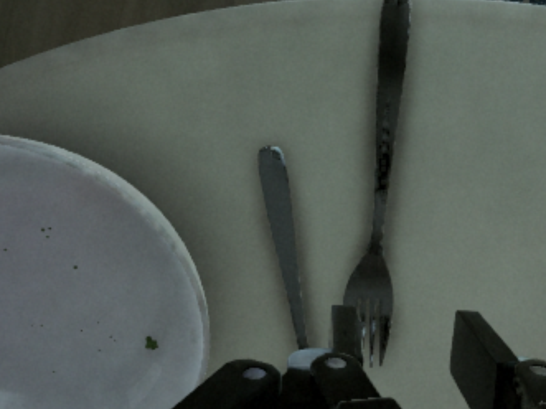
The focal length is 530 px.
How far away does the silver spoon near x=284, y=221 sit from the point where this was shot? [centimeters] Just the number.
27.2
distance camera the silver fork near x=395, y=9
[centimeters] Just the number.
23.3
Can you estimate how far the silver spoon near x=284, y=221 is from the surface at x=502, y=89? [centimeters] Just the number.
12.5
distance camera the surface at x=523, y=193
[centimeters] Just the number.
26.0
Report the point-to-point distance between the silver fork near x=395, y=9 and the surface at x=310, y=220. [centimeters] Just the number.
11.1
How far from the camera would you say the surface at x=502, y=89 is? [centimeters] Just the number.
24.3
